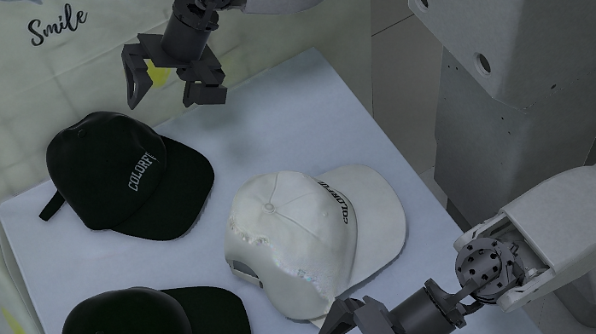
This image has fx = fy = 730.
Does the width of the black cap near (155, 178) exceed 100mm?
A) Yes
B) No
A)

Does the width of the white cap near (291, 247) exceed 400mm?
A) No
B) Yes
A)

Can you tell how far the black cap near (155, 178) is from the camera?
A) 1143mm
B) 2148mm
A)

Please determine how far apart the black cap near (155, 178) and the white cap near (291, 247) are.
A) 660mm
B) 318mm
B)

What does the black cap near (155, 178) measure lengthwise?
A) 422mm
B) 258mm
B)

